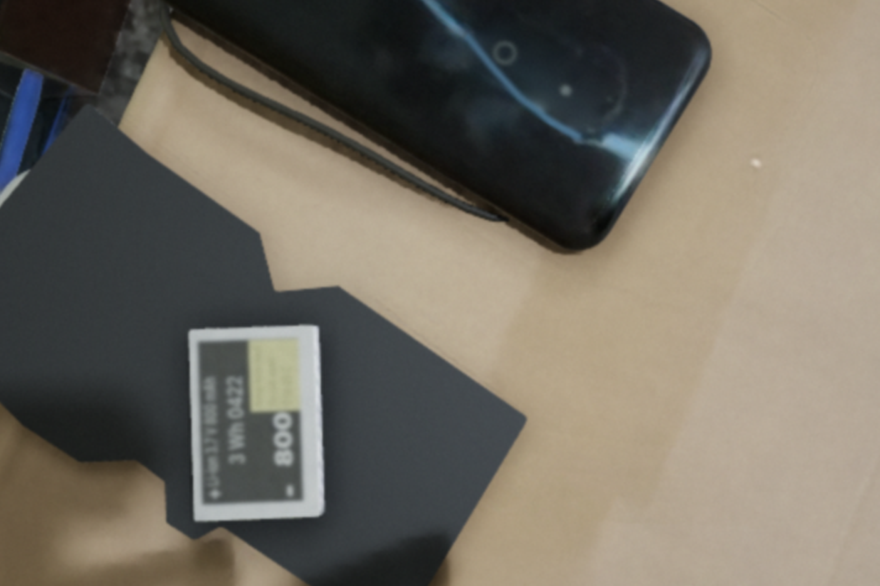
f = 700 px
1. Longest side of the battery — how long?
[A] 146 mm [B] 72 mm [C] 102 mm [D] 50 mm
D
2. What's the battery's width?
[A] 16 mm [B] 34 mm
B
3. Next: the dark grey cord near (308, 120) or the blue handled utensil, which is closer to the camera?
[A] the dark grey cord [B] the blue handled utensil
A
